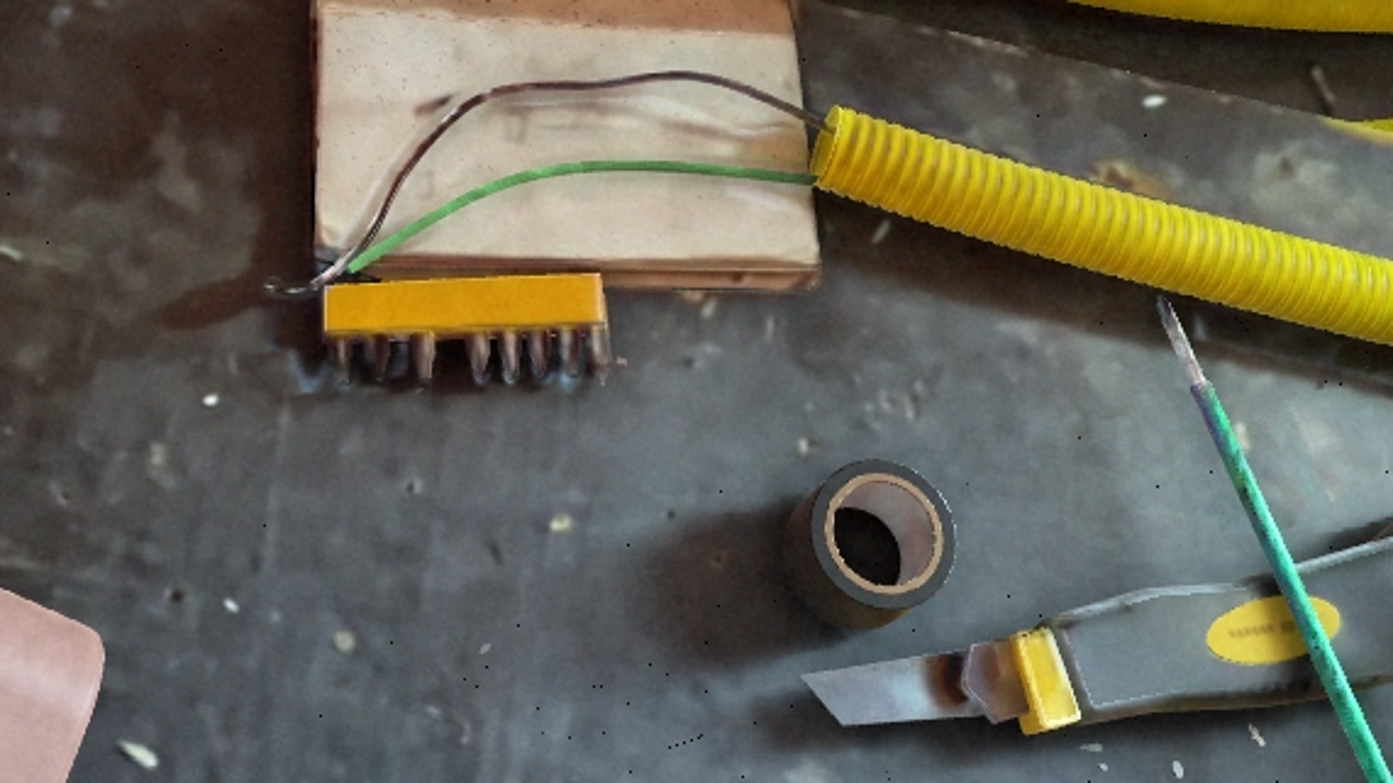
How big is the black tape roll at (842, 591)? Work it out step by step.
Real size ≈ 4.7 cm
Opposite edges: (807, 608), (931, 484)
Size in pixels = √((931 - 807)² + (608 - 484)²) = 175 px
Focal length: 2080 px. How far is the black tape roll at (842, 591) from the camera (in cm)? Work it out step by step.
Depth = focal length × real size / size in pixels = 2080 × 4.7 / 175 = 55.9 cm
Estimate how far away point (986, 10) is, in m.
0.750
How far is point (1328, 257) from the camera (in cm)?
60.1
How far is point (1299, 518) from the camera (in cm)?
59.3
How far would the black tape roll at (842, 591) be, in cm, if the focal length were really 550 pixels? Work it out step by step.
Depth = focal length × real size / size in pixels = 550 × 4.7 / 175 = 14.8 cm
